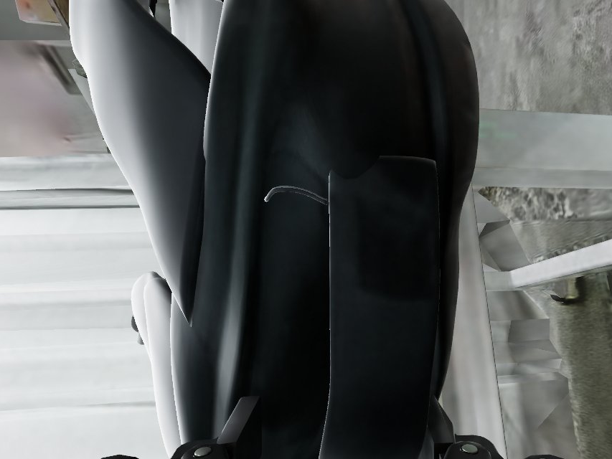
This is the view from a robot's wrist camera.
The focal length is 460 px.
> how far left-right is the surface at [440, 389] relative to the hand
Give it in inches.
Right by 1.5 inches
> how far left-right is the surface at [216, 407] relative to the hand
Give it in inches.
Left by 1.8 inches
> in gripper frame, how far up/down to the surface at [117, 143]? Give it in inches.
Up by 4.0 inches
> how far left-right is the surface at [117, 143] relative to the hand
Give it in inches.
Left by 3.4 inches
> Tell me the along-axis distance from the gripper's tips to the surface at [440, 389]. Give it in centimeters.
0.6 centimeters
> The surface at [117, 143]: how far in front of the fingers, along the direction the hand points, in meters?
0.023 meters
